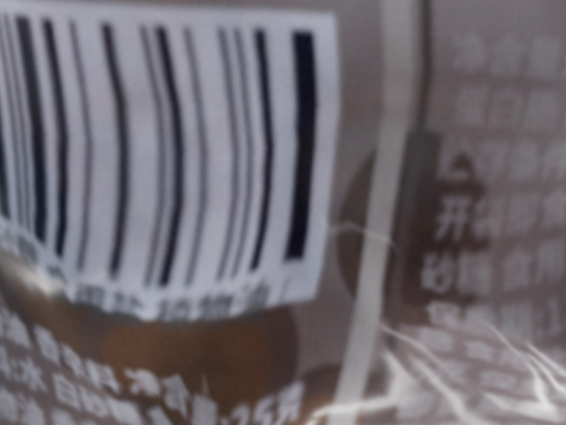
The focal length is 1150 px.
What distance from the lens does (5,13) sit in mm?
78

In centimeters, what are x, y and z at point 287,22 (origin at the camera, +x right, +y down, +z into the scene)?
(0.0, -1.2, 7.6)

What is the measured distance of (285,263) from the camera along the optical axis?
0.08 metres

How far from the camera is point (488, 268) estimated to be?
72 millimetres

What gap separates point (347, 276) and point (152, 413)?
18 millimetres

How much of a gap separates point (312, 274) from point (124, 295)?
0.01 m

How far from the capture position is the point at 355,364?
7.8 cm

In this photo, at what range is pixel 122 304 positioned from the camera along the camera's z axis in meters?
0.08

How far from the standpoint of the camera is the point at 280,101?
77 mm

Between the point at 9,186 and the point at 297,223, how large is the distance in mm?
21

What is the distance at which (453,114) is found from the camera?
7.4cm

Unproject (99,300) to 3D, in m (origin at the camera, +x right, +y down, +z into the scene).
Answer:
(-0.012, 0.006, 0.076)

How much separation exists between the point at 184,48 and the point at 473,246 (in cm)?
2.3

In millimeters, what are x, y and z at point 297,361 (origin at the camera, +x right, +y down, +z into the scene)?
(1, 10, 77)

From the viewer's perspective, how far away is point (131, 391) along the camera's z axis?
8.1 centimetres

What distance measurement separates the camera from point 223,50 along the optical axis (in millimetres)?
76
